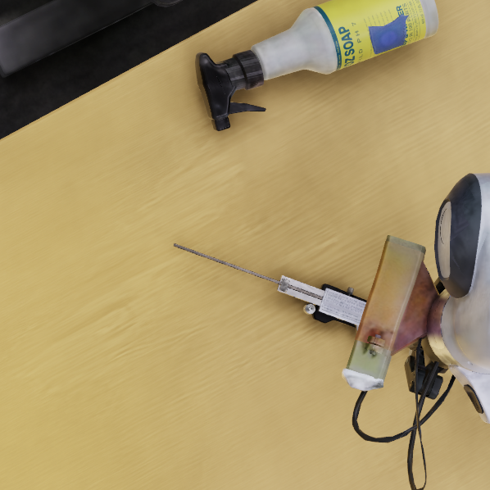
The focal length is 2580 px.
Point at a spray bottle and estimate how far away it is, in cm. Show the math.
Position in the image: (345, 17)
Edges: (333, 0), (356, 62)
Size in pixels = √((356 − 333)² + (62 − 0)²) = 66 px
Physical size ≈ 6.7 cm
Depth = focal length × physical size / size in pixels = 2580 × 6.7 / 66 = 261.9 cm
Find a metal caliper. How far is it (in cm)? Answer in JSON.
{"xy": [326, 310], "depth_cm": 256.7}
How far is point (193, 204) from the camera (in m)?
2.576
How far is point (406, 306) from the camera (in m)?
2.403
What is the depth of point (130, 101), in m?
2.574
